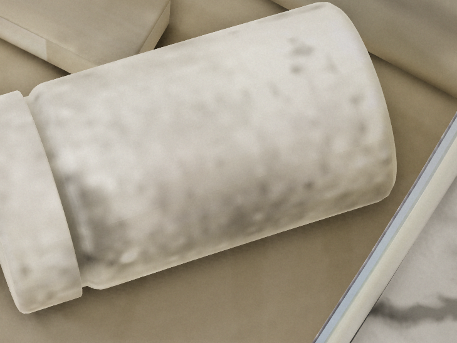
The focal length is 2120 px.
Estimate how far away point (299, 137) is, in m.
0.485
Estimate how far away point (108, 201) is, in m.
0.478
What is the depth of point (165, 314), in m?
0.516
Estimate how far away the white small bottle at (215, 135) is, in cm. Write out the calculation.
Real span: about 5.0 cm
Edge pixels: (186, 40), (248, 242)
Apparent span = sqrt((248 - 186)^2 + (242 - 40)^2) = 211 px
Depth = focal length * real span / apparent span = 2120 * 5.0 / 211 = 50.2 cm
